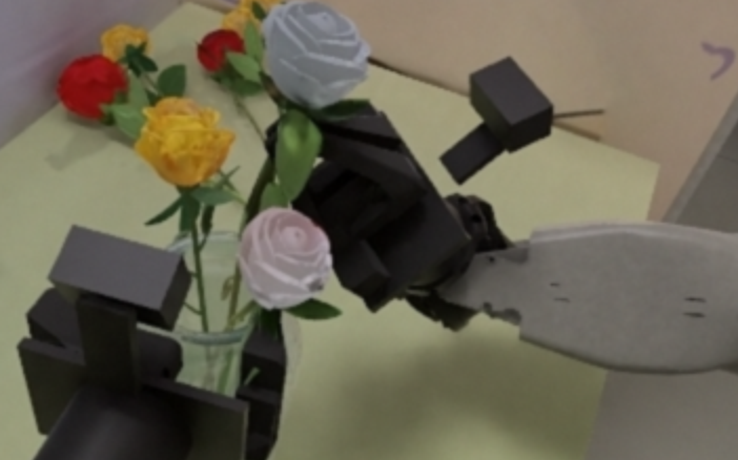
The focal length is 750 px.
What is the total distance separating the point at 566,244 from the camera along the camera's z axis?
1.507 ft

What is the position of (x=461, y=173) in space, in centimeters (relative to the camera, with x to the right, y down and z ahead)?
(5.0, -3.1, 41.7)

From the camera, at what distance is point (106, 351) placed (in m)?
0.269

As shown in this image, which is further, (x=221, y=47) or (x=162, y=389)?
(x=221, y=47)

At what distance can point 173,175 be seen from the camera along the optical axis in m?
0.381

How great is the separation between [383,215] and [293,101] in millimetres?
82

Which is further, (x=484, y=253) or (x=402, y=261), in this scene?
(x=484, y=253)

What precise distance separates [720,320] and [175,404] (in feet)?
1.039

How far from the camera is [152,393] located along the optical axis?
305mm

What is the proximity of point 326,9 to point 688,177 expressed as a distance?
0.693 meters

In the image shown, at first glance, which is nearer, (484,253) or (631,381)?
(484,253)

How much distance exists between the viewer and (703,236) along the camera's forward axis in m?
0.448

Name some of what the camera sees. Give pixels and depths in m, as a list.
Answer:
- pale blue rose (316,76): 0.308 m
- yellow rose (175,150): 0.370 m

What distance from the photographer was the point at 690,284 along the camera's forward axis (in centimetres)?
44.6

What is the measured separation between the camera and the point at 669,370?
0.453 metres

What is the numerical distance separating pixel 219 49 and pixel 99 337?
607mm

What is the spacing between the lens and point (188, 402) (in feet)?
0.994

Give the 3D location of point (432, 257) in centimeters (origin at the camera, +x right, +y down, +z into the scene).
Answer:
(3.2, 1.4, 39.0)
